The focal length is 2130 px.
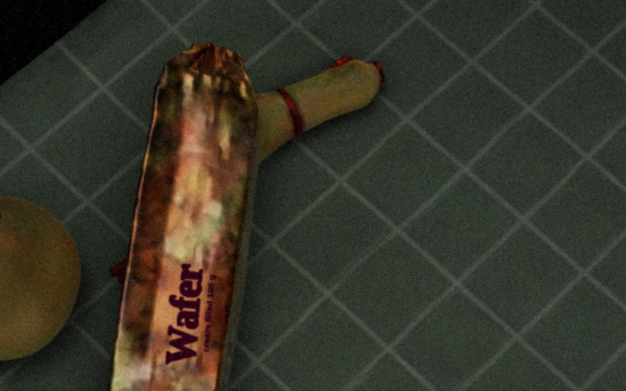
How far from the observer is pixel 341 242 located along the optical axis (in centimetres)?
100.4

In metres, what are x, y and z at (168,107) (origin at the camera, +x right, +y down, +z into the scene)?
(-0.064, -0.039, 0.949)

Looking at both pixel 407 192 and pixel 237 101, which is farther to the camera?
pixel 407 192

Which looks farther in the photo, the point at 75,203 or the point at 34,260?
the point at 75,203

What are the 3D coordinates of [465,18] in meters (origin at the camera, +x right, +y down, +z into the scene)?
(0.076, -0.088, 1.062)

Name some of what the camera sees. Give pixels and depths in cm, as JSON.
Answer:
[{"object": "yellow rubber chicken toy", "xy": [328, 93], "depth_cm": 101.4}, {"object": "golden snack package", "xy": [175, 353], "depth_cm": 92.5}]

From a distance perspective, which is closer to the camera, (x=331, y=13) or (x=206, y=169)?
(x=206, y=169)

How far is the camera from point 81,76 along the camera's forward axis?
1.03 meters

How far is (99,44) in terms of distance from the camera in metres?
1.04

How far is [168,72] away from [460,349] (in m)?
0.19

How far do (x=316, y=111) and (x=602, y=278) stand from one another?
156 millimetres

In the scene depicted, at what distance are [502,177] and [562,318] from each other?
0.08 m

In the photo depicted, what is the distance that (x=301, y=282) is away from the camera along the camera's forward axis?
3.262 feet

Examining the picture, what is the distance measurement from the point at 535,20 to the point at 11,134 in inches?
10.44

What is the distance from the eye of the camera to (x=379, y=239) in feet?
3.30

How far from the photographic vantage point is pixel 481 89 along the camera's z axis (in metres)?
1.04

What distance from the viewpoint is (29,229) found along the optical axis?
93.0 centimetres

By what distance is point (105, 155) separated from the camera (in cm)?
101.9
